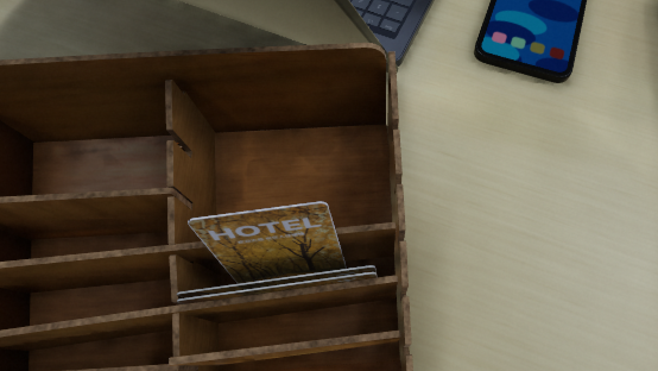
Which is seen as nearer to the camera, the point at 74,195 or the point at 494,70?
the point at 74,195

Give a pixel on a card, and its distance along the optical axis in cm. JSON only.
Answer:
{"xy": [194, 300], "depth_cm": 19.3}

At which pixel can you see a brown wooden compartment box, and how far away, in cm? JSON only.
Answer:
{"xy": [70, 270], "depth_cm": 21.5}

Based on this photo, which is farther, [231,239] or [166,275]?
[166,275]

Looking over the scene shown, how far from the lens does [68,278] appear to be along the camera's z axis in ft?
0.755

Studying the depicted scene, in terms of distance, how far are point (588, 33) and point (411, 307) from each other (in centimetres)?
27.8

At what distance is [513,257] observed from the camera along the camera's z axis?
26.6cm

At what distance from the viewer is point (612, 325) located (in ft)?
0.794

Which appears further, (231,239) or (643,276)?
(643,276)

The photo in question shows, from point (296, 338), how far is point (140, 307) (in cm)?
8.5

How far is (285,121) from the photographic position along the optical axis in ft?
0.768

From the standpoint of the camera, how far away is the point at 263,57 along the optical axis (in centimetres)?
18.5

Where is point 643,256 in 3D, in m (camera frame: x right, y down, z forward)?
(0.212, 0.047, 0.254)

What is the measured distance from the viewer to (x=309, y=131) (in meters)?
0.238

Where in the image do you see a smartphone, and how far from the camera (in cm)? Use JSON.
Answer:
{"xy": [551, 11], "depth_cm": 32.9}

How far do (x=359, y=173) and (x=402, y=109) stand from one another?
0.110 meters

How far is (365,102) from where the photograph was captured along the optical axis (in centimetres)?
21.5

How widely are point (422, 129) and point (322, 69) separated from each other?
0.143 meters

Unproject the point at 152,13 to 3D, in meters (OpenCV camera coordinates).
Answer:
(-0.151, -0.156, 0.392)

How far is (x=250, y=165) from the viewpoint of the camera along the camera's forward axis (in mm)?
242
